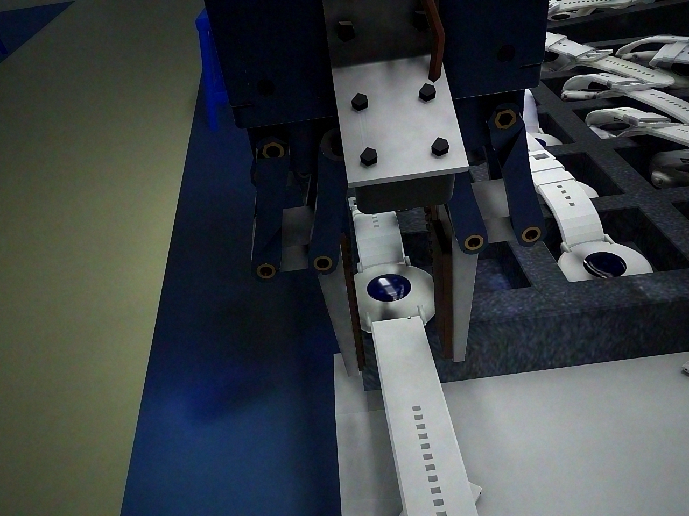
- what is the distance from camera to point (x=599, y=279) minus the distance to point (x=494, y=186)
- approx. 74 mm
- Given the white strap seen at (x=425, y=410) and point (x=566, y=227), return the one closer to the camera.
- the white strap seen at (x=425, y=410)
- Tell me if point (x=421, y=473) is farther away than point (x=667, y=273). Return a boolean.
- false
